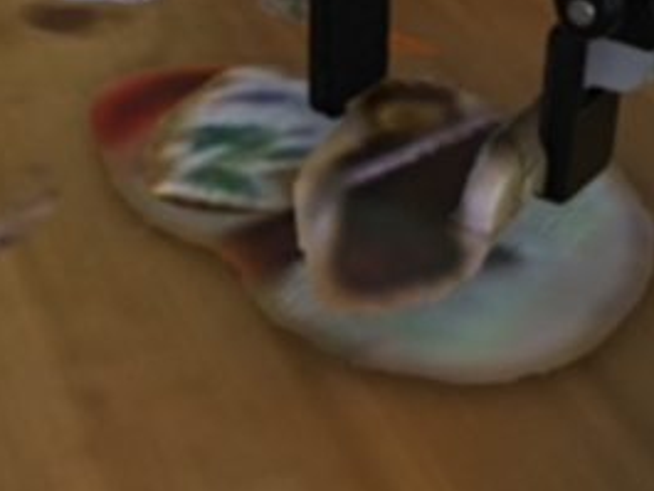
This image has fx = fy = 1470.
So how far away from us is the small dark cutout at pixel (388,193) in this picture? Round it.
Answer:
29cm
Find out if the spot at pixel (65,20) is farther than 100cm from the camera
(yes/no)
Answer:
no
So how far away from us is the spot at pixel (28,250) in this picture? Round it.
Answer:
32cm
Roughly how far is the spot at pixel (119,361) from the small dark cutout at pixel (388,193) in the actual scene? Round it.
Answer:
6cm
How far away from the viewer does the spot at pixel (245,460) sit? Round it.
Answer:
27cm
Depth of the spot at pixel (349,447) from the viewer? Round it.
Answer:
27cm
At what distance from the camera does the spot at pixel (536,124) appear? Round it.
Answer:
28cm
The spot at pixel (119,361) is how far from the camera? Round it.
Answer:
29cm
